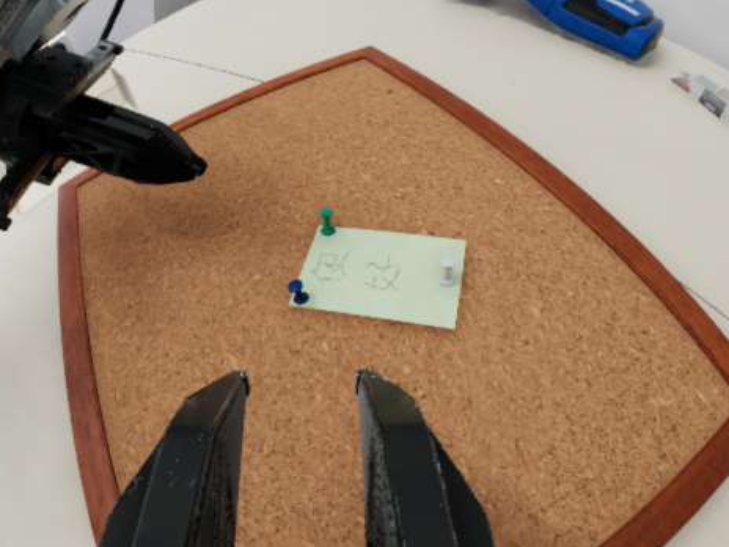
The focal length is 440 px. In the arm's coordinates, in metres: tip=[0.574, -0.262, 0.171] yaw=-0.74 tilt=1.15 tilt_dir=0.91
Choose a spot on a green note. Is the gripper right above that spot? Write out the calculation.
Green note: pixel (396, 288)
Spot straight below the gripper: (346, 466)
Error right in the picture ≈ 0.026 m
Error up in the picture ≈ 0.079 m
Picture right, in the arm's axes = (cos(yaw), sin(yaw)) = (cos(-0.74), sin(-0.74)) = (0.738, -0.674)
Picture up, in the arm's axes = (-sin(yaw), cos(yaw)) = (0.674, 0.738)
Move = error right * picture right + error up * picture up = 0.026 * (0.738, -0.674) + 0.079 * (0.674, 0.738) = (0.072, 0.041) m
Target = tip + move = (0.574, -0.262) + (0.072, 0.041) = (0.646, -0.221) m
Distance to move = sqrt(0.072^2 + 0.041^2) = 0.083 m
Lined up (within 0.02 m)? 0.083 >= 0.02, so no
